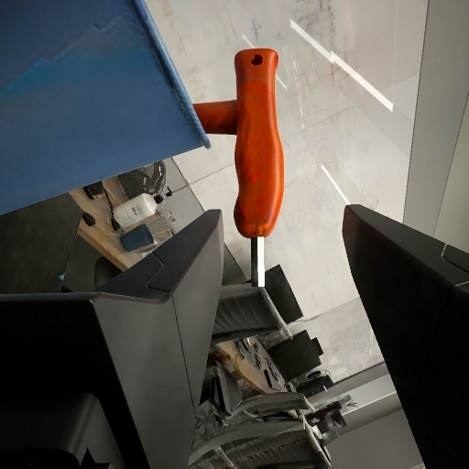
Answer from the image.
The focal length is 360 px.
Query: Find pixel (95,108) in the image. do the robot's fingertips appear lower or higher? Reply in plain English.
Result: The robot's fingertips are lower in the image.
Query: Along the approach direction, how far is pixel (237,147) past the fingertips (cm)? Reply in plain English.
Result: Counting only the direction the gripper points, pixel (237,147) is ahead of the jaw tips by 3.6 cm.
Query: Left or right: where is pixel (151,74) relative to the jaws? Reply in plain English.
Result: To grasp pixel (151,74), the jaws have to slide left.
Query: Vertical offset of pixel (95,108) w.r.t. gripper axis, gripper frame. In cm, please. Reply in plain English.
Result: The up/down move of the end effector in its own frame that lines it up with pixel (95,108) is 2.9 cm up.
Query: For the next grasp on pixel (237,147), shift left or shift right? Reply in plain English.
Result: To bring the tool in line with pixel (237,147), nudge it left.
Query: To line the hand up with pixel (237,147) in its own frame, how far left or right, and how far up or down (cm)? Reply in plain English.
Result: In the gripper frame, pointing the fingers straight at pixel (237,147) calls for a shift of 1.5 cm left and 1.3 cm up.
